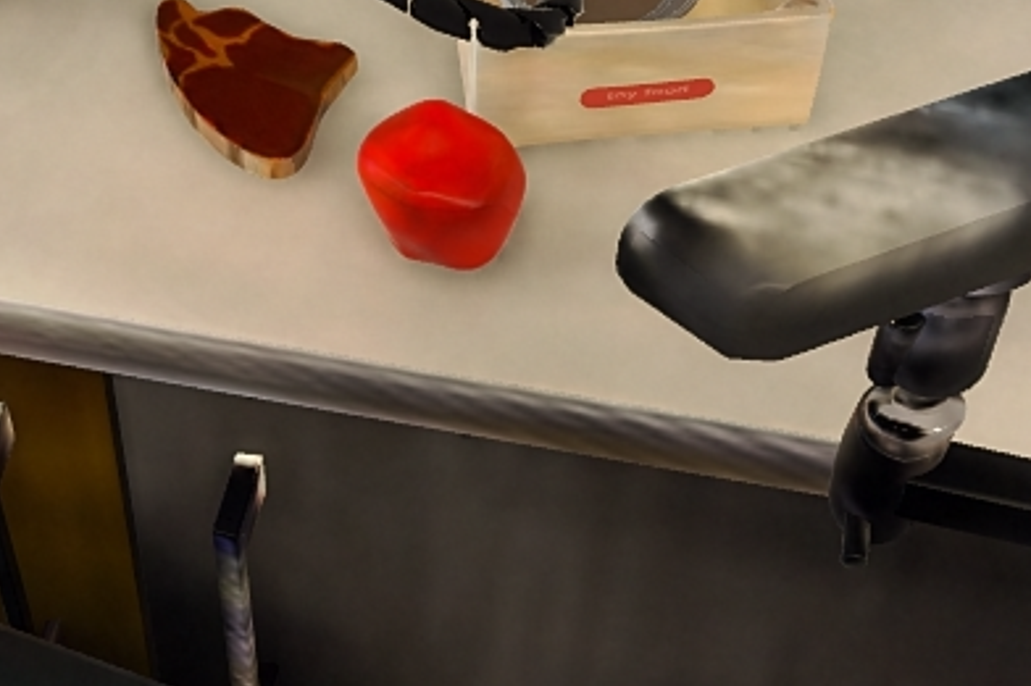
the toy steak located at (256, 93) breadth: 6.8 cm.
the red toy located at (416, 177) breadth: 5.6 cm.
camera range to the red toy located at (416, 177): 82.9 cm.
